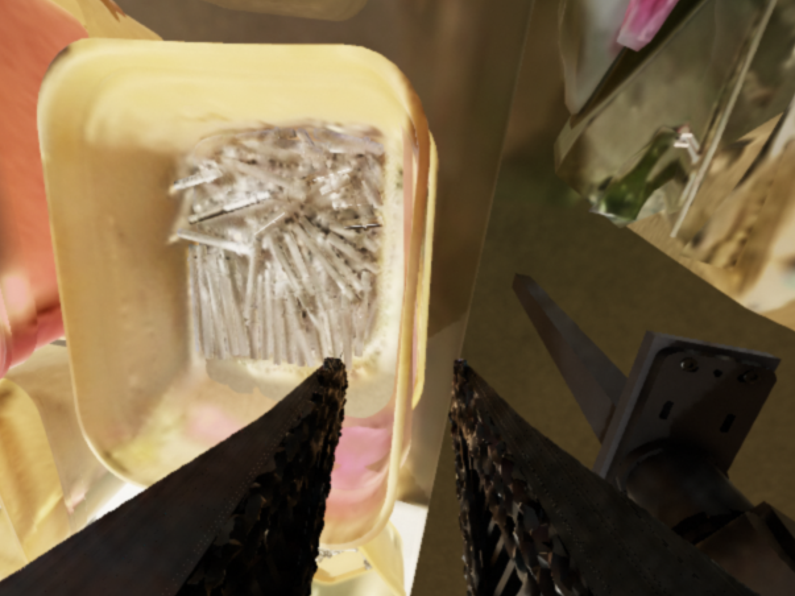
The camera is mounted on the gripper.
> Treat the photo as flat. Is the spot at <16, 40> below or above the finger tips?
Above
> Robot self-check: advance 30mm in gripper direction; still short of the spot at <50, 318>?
Yes
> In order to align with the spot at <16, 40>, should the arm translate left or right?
Left
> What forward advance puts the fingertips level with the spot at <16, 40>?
Roughly 0.103m
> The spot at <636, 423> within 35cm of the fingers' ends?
Yes
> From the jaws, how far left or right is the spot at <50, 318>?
0.166m left
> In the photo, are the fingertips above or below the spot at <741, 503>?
Above
